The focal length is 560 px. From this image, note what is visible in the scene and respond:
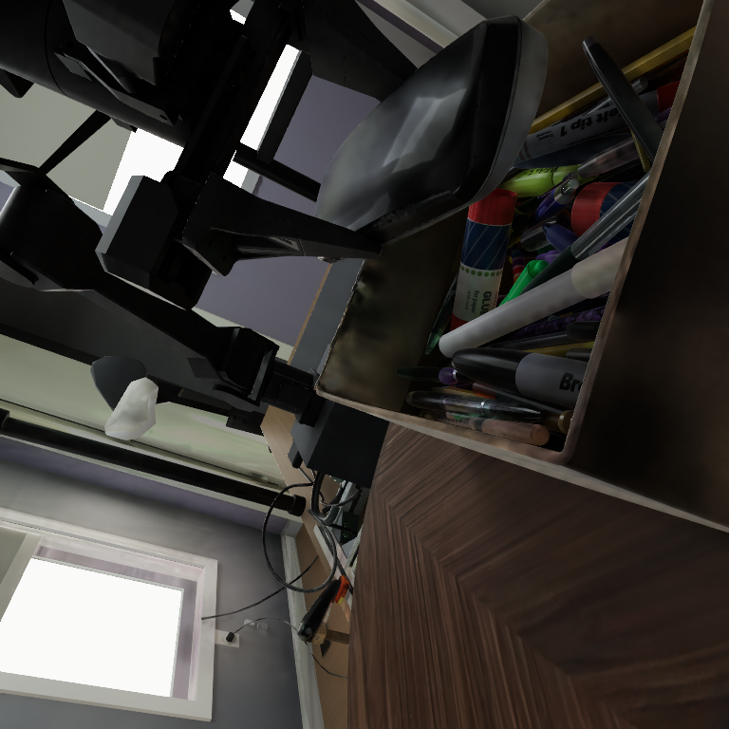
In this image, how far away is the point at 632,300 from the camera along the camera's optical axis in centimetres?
13.9

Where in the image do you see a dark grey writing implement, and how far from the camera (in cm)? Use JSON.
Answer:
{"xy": [617, 84], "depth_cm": 22.2}

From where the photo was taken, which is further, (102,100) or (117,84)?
(102,100)

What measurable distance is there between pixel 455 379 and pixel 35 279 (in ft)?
1.231

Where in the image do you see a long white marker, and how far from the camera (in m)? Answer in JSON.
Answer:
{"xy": [493, 326], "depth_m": 0.280}

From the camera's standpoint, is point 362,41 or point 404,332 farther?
point 404,332

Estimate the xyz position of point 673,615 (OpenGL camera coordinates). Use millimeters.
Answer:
(114, -93, -206)

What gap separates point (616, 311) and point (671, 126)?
0.051m

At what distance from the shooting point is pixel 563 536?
26.8cm

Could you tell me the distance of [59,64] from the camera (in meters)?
0.229

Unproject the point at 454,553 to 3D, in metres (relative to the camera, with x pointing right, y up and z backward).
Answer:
(0.055, -0.116, -0.341)

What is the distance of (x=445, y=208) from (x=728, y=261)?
0.084m

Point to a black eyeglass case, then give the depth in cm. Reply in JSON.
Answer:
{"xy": [463, 97], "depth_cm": 17.1}

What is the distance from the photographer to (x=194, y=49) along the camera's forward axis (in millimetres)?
217

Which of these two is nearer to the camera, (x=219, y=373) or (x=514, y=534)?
(x=514, y=534)

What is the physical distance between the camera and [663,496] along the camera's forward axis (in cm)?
14.4

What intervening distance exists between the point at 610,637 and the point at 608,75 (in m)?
0.226

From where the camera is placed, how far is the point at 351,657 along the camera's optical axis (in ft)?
1.332

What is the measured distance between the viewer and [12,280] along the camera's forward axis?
1.556 feet

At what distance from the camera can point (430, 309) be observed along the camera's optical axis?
37.6 centimetres
